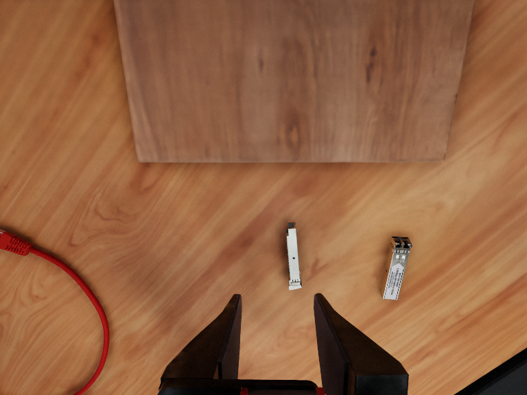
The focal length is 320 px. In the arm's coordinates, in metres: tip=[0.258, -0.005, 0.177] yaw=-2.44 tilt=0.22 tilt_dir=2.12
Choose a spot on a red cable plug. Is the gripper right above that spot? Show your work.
Red cable plug: pixel (5, 241)
Where the gripper would land: (277, 253)
Error right in the image ≈ -0.225 m
Error up in the image ≈ 0.014 m
Image right, in the arm's axes = (cos(yaw), sin(yaw)) = (cos(-2.44), sin(-2.44)) = (-0.764, -0.645)
Image up, in the arm's axes = (-sin(yaw), cos(yaw)) = (0.645, -0.764)
Move = error right × image right + error up × image up = -0.225 × (-0.764, -0.645) + 0.014 × (0.645, -0.764) = (0.181, 0.134) m
New position = tip + move = (0.258, -0.005) + (0.181, 0.134) = (0.439, 0.129) m
Distance to move = √(0.181² + 0.134²) = 0.225 m
Lined up (within 0.02 m)? 0.225 ≥ 0.02, so no
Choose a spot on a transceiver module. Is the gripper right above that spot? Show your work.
Transceiver module: pixel (393, 280)
Where the gripper would land: (277, 253)
Error right in the image ≈ 0.098 m
Error up in the image ≈ -0.019 m
Image right, in the arm's axes = (cos(yaw), sin(yaw)) = (cos(-2.44), sin(-2.44)) = (-0.764, -0.645)
Image up, in the arm's axes = (-sin(yaw), cos(yaw)) = (0.645, -0.764)
Move = error right × image right + error up × image up = 0.098 × (-0.764, -0.645) + (-0.019) × (0.645, -0.764) = (-0.087, -0.049) m
New position = tip + move = (0.258, -0.005) + (-0.087, -0.049) = (0.171, -0.054) m
Distance to move = √((-0.087)² + (-0.049)²) = 0.100 m
Lined up (within 0.02 m)? 0.100 ≥ 0.02, so no
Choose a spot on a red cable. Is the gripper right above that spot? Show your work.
Red cable: pixel (106, 334)
Where the gripper would land: (277, 253)
Error right in the image ≈ -0.159 m
Error up in the image ≈ -0.086 m
Image right, in the arm's axes = (cos(yaw), sin(yaw)) = (cos(-2.44), sin(-2.44)) = (-0.764, -0.645)
Image up, in the arm's axes = (-sin(yaw), cos(yaw)) = (0.645, -0.764)
Move = error right × image right + error up × image up = -0.159 × (-0.764, -0.645) + (-0.086) × (0.645, -0.764) = (0.066, 0.168) m
New position = tip + move = (0.258, -0.005) + (0.066, 0.168) = (0.324, 0.163) m
Distance to move = √(0.066² + 0.168²) = 0.180 m
Lined up (within 0.02 m)? 0.180 ≥ 0.02, so no
